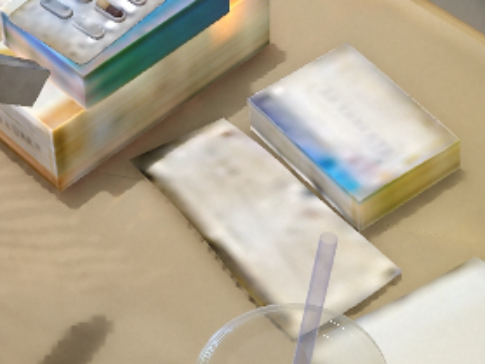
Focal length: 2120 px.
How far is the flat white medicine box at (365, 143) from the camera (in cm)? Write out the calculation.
Real size ≈ 10.4 cm
Endpoints: (290, 73), (418, 193)
Apparent size = √((418 - 290)² + (193 - 73)²) = 175 px
Depth = focal length · real size / apparent size = 2120 · 10.4 / 175 = 126.0 cm
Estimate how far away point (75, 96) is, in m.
1.154
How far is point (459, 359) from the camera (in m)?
1.095
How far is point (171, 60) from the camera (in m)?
1.188
